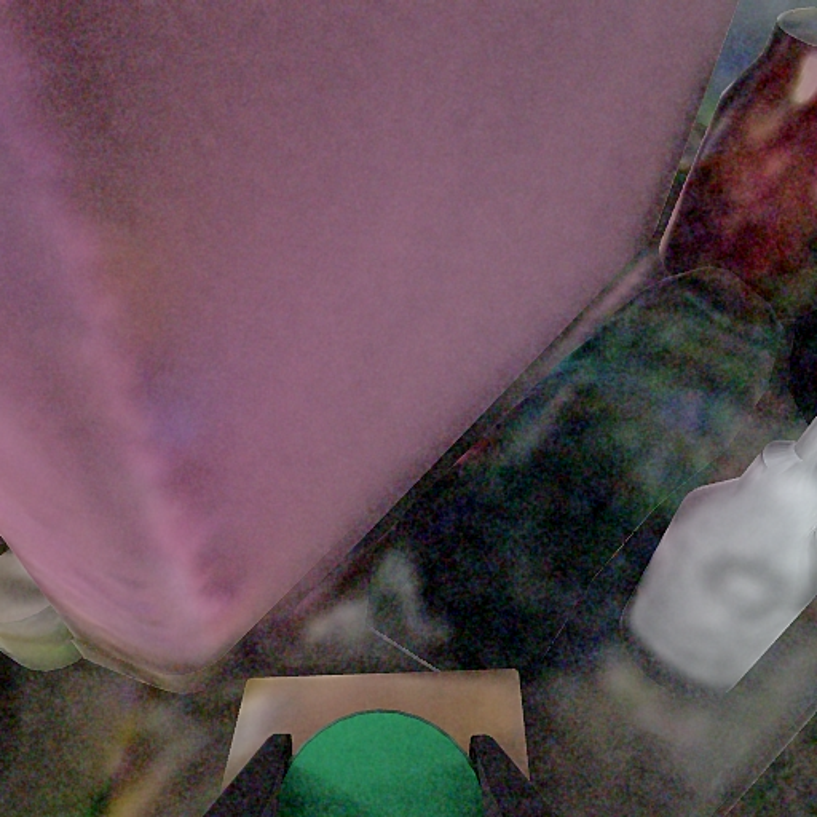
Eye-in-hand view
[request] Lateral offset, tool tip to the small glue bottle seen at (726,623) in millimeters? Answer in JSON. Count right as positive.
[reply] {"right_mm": 74}
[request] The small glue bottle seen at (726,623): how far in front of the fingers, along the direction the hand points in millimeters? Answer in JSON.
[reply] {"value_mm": 41}
